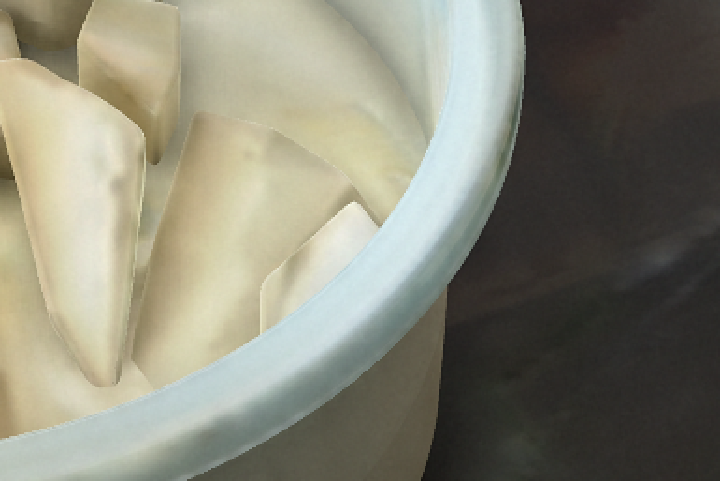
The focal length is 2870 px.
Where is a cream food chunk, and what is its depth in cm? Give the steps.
Pixel: (47, 118)
Edges: (28, 230), (141, 200)
Apparent size = sqrt((141 - 28)^2 + (230 - 200)^2) = 117 px
Actual size ≈ 2.1 cm
Distance = focal length * actual size / apparent size = 2870 * 2.1 / 117 = 51.5 cm
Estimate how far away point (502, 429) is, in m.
0.572
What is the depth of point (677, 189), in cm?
62.2
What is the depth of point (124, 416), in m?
0.433
